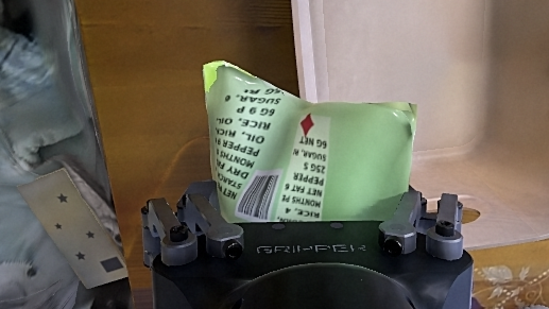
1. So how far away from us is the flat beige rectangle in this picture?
45.9 centimetres
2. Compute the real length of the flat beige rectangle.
15.3 centimetres
